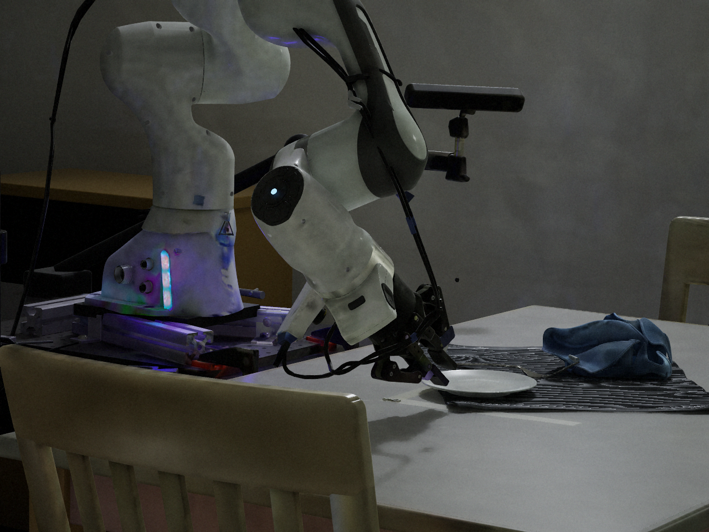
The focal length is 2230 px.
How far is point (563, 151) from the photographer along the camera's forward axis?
430.0 cm

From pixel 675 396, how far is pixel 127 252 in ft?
2.605

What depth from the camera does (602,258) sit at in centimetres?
427.5

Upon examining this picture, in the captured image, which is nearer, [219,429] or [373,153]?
[219,429]

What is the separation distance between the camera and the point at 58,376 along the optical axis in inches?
84.09

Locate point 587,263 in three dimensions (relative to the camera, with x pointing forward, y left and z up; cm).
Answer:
(429.4, -44.9, 0.5)

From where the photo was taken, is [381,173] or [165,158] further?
[165,158]

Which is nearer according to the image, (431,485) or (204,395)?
(204,395)

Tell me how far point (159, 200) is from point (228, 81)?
18.6cm

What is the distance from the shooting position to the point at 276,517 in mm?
2048

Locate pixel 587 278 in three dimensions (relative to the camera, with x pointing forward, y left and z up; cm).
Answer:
(429.7, -45.0, -2.4)

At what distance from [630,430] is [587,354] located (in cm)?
30.2

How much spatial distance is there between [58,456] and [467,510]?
48.1 centimetres

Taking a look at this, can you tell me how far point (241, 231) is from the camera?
452.0 centimetres

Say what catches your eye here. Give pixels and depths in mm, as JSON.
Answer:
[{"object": "blue cloth napkin", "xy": [643, 354], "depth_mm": 2796}, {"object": "wooden chair", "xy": [172, 439], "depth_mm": 2071}, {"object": "white plate", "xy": [466, 379], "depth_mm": 2735}]

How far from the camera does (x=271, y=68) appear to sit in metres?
2.979

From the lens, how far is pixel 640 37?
4.181 meters

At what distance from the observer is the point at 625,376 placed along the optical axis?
2800 millimetres
